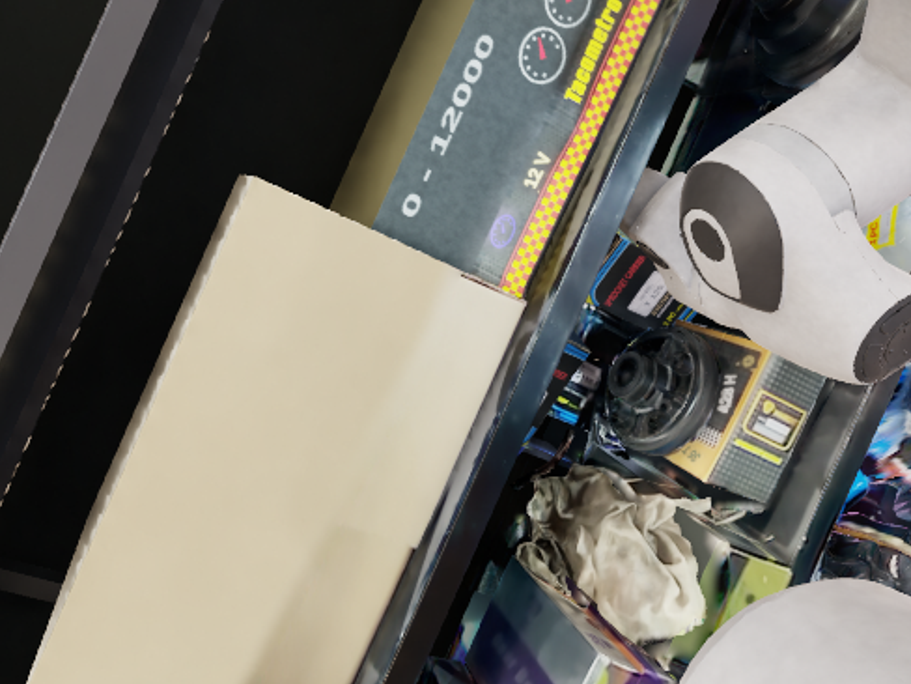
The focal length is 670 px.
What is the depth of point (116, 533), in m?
0.44
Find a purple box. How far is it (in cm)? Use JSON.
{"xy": [659, 681], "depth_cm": 52.5}
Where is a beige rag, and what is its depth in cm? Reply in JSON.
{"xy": [579, 507], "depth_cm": 67.1}
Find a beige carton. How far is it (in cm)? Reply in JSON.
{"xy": [314, 425], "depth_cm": 46.6}
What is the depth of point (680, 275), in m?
0.53
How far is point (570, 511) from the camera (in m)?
0.67
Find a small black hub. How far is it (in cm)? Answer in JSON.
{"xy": [643, 393], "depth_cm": 61.7}
